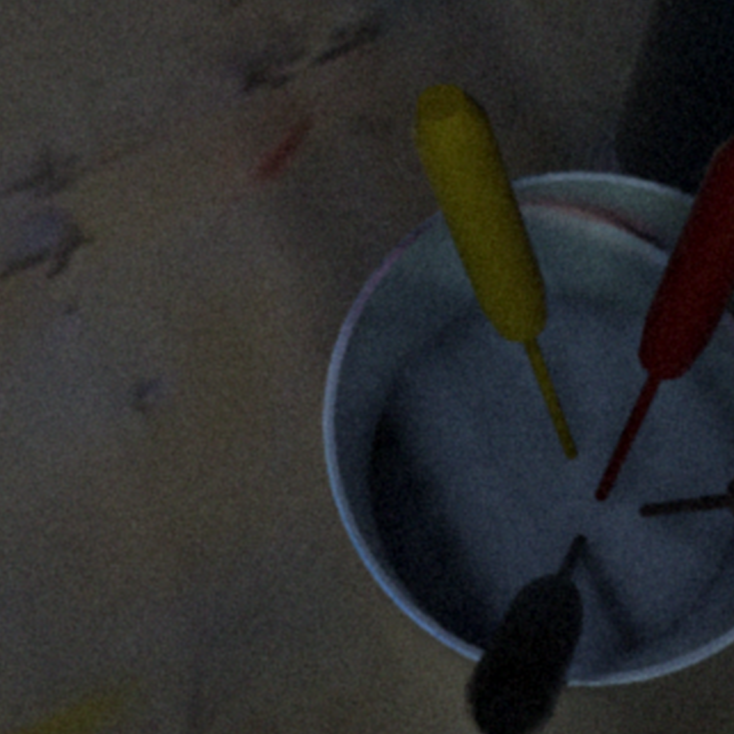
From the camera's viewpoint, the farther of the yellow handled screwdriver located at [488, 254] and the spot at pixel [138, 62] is the spot at pixel [138, 62].
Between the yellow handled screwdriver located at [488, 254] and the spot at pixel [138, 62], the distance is 18.2 cm.
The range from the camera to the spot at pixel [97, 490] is 47.9 cm.
